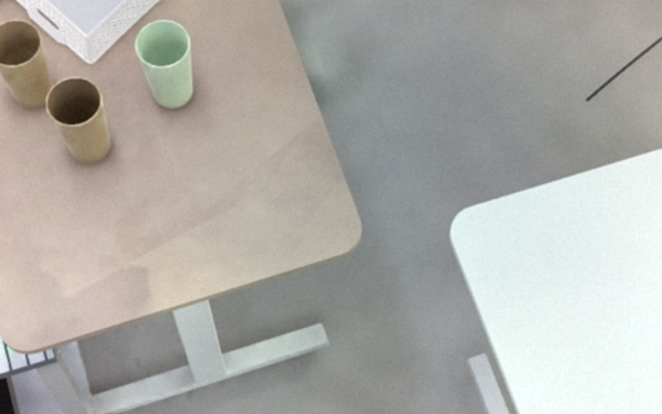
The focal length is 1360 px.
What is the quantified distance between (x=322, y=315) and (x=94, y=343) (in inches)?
20.34

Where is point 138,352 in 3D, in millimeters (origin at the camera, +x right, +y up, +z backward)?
(-431, -327, -3055)

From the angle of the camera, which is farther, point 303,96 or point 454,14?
point 454,14

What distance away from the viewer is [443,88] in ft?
10.901

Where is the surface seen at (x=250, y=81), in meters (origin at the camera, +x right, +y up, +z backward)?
(-0.137, 0.214, -2.309)

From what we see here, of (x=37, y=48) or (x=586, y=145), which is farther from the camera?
(x=586, y=145)

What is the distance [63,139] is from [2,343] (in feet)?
1.176

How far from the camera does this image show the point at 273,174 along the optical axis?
223.9 centimetres

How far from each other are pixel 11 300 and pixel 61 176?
22.6 cm

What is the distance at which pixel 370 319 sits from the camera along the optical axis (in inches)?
121.51

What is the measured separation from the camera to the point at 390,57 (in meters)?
3.357

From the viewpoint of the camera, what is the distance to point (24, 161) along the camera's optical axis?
224.8 cm

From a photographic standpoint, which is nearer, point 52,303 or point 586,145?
point 52,303

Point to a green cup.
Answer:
[163,53]

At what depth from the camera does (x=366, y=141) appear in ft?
10.712

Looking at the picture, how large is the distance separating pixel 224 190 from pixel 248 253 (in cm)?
11.8

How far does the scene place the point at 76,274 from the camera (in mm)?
2169

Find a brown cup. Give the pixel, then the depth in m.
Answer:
(11, 36), 2.205 m

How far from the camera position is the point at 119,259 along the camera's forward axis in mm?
2179
